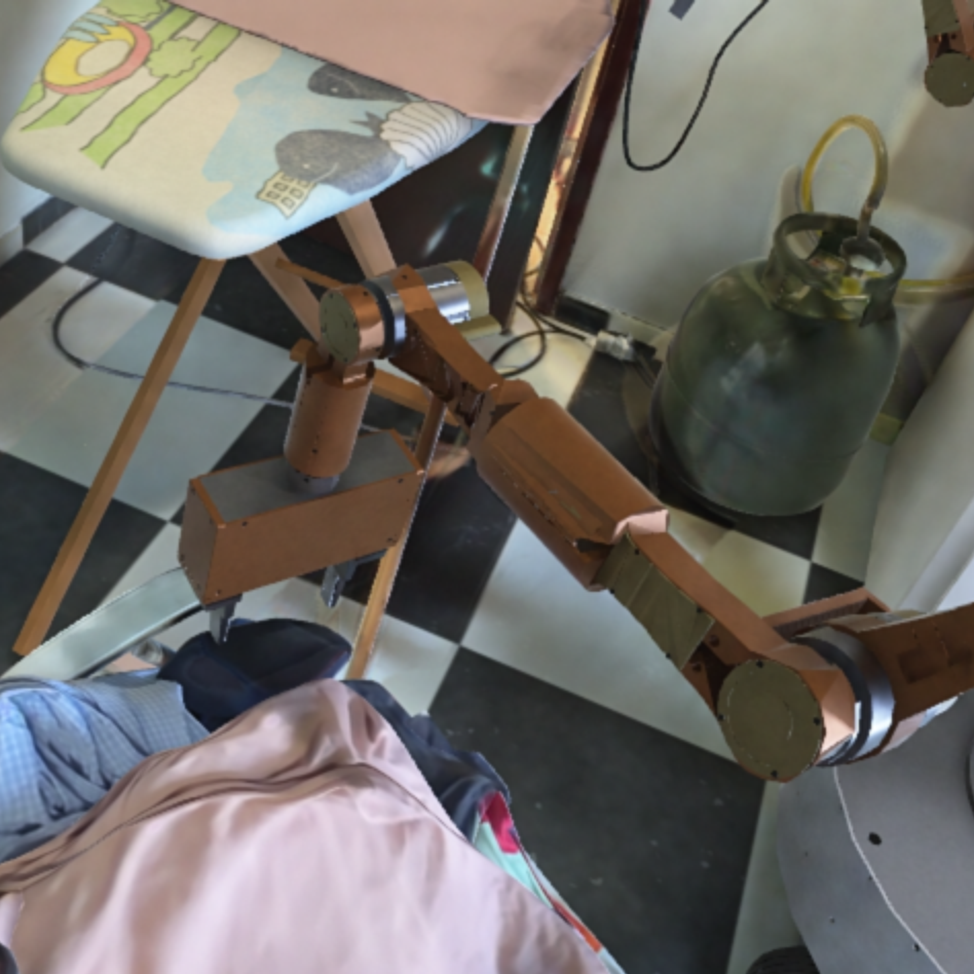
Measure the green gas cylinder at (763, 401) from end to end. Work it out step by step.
True size ≈ 46.0 cm
Edges: (717, 503), (848, 216)
Size in pixels = sqrt((848 - 717)^2 + (503 - 216)^2) = 315 px
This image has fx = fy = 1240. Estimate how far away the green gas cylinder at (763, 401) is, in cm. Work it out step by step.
Distance = focal length * true size / size in pixels = 1240 * 46.0 / 315 = 181.1 cm
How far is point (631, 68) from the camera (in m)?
1.488
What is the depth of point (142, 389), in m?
1.421
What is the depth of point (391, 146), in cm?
95.6
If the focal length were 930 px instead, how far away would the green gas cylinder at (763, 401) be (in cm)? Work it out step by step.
Distance = focal length * true size / size in pixels = 930 * 46.0 / 315 = 135.8 cm
